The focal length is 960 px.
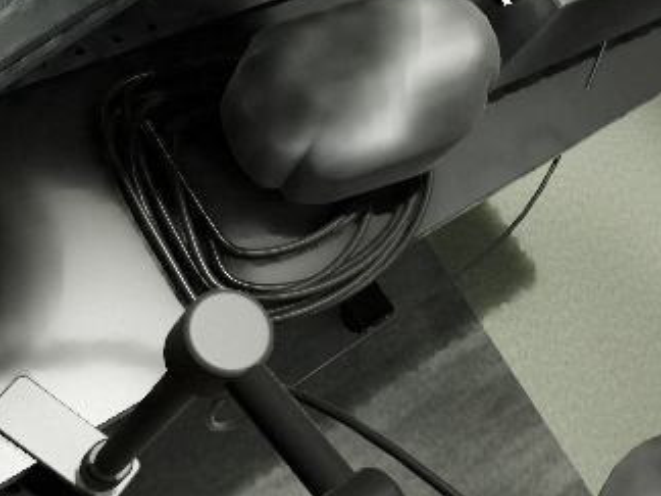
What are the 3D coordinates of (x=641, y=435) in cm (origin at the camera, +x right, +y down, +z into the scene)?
(58.8, 35.6, 178.2)

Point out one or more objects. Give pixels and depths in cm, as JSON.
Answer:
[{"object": "rounded case", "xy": [372, 127], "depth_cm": 54.7}, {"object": "cable coil", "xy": [313, 288], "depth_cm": 57.9}]

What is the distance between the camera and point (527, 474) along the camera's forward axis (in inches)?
65.02

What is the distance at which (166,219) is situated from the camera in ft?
1.86

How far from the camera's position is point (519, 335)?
1768 mm

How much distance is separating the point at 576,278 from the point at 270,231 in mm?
1386

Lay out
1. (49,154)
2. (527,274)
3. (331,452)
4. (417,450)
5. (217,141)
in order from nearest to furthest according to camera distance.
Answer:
1. (331,452)
2. (49,154)
3. (217,141)
4. (417,450)
5. (527,274)

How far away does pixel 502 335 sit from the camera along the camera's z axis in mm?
1754

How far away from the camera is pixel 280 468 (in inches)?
58.70

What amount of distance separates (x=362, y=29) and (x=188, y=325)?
28.5 centimetres

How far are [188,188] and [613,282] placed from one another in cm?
149.9

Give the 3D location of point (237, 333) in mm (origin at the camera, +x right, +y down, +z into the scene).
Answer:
(-30, 28, 330)

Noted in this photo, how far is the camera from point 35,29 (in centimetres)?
53.7

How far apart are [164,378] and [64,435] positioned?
152 mm

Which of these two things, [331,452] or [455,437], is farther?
[455,437]

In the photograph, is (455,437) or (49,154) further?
(455,437)

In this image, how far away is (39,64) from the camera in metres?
0.57

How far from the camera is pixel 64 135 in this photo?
0.57 metres
